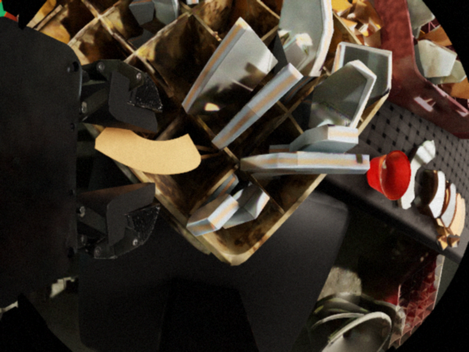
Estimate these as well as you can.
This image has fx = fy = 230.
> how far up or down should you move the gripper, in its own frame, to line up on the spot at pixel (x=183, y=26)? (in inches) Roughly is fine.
up 6 inches
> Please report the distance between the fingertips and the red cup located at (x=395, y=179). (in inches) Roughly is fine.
16 inches
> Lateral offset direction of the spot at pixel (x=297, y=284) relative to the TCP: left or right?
right
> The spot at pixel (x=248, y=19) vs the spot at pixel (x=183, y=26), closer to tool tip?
the spot at pixel (x=183, y=26)
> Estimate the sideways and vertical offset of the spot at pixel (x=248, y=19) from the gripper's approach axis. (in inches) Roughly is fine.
right 3 inches; up 7 inches
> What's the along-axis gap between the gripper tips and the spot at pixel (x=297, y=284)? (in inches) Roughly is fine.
11 inches
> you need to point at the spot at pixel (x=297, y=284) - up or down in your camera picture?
down
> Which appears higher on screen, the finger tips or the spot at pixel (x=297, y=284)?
the finger tips
